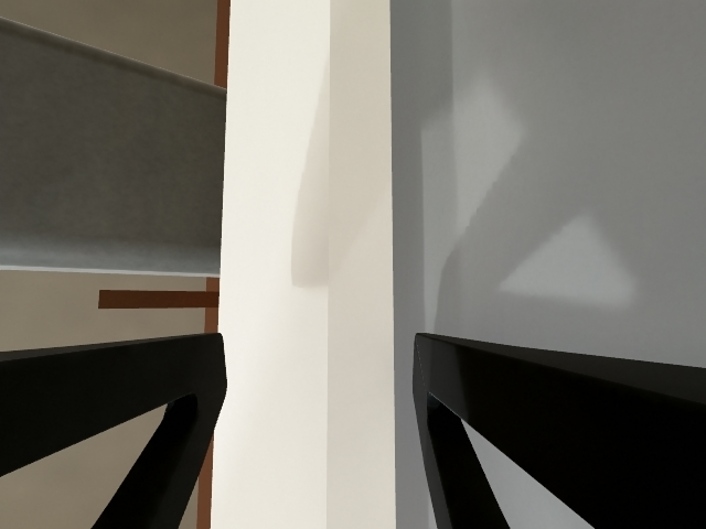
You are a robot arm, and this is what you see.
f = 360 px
Q: Distance, point (442, 434) to point (59, 52) in cm? No need to be exact. Leave out the unit.
A: 34
Q: Can you estimate how far point (195, 88) is from point (153, 155) in cm? No need to be exact. Leave out the unit.
A: 7
Q: How much farther from the camera is point (108, 234) than point (231, 302) in cm? No need to be exact. Leave out the unit.
A: 9
Q: How far away from the viewer does point (488, 418) sit in cm? No need to be exact. Leave out the unit.
A: 4
Q: Length of the straight line joining point (231, 302) and point (108, 234) in cm? No need to be exact. Leave out the unit.
A: 16
Q: the depth at point (195, 88) in cm? No need to be exact. Leave out the unit.
A: 30
Q: Point (442, 434) is how far from the camera in cm? No need to be exact. Leave out the unit.
A: 6
